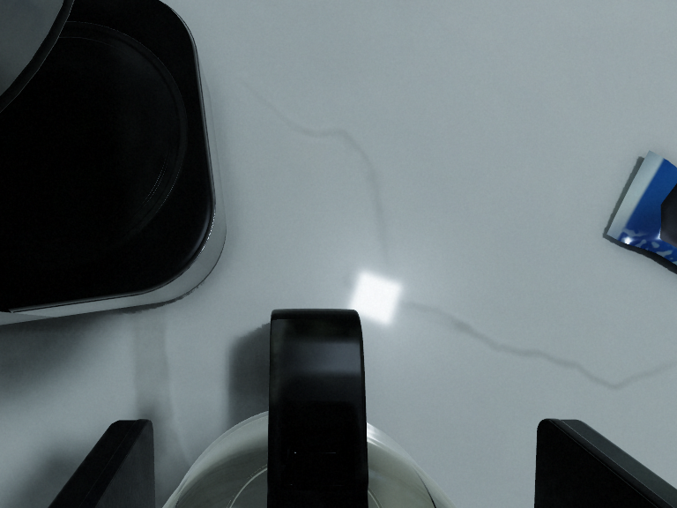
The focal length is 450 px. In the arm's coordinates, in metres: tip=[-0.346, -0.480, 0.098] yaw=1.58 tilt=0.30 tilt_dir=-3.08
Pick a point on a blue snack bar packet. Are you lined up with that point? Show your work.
Blue snack bar packet: at (668, 211)
Spot straight below the gripper: (324, 416)
Error right in the image ≈ 0.177 m
Error up in the image ≈ 0.082 m
Image right, in the arm's axes = (cos(yaw), sin(yaw)) = (cos(1.58), sin(1.58)) = (-0.009, 1.000)
Image up, in the arm's axes = (-sin(yaw), cos(yaw)) = (-1.000, -0.009)
Move = error right × image right + error up × image up = 0.177 × (-0.009, 1.000) + 0.082 × (-1.000, -0.009) = (-0.084, 0.176) m
Target = tip + move = (-0.346, -0.480) + (-0.084, 0.176) = (-0.430, -0.304) m
Length of the move = √((-0.084)² + 0.176²) = 0.195 m
Lined up (within 0.02 m)? 0.195 ≥ 0.02, so no
